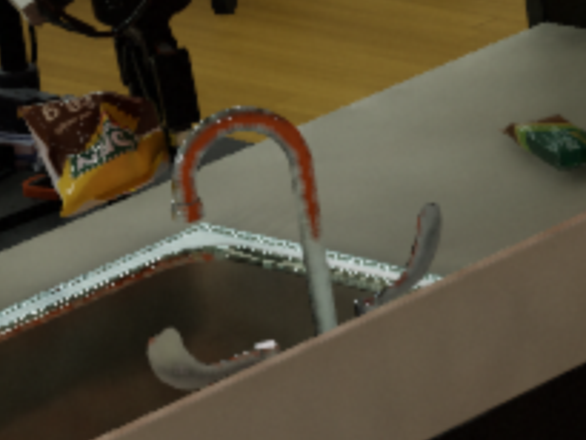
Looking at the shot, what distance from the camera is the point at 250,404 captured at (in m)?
3.371

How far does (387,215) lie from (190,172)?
0.505 metres

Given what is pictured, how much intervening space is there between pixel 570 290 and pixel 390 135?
60.9 centimetres

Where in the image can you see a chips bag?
[90, 164]

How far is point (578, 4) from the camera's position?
4.374 metres

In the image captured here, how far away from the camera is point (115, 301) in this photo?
3908mm

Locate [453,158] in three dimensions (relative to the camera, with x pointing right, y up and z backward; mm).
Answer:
(134, 51, -4083)

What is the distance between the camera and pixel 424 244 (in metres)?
3.637

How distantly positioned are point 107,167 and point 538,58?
2.539 ft

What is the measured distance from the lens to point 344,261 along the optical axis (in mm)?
3871

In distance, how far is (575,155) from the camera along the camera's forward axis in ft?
13.142

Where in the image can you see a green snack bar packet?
(544,144)

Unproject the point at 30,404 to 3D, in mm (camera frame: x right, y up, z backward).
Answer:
(-208, -146, -3860)

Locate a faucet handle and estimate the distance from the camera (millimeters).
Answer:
(178, 372), 3480 millimeters

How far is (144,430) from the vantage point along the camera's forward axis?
3.306m

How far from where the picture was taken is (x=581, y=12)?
437.5 cm

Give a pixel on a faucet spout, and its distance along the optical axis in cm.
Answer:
(307, 198), 351.0 cm
